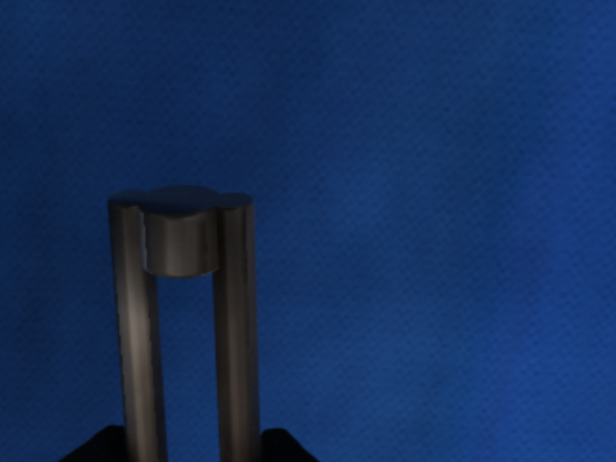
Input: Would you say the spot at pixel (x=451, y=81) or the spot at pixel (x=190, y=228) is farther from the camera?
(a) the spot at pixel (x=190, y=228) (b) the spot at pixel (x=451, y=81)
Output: b
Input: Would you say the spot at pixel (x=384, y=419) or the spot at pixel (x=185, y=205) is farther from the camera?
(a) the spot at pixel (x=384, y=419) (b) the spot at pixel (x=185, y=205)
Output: a
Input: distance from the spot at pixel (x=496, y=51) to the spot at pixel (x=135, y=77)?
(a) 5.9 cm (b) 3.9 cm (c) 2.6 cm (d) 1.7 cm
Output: a
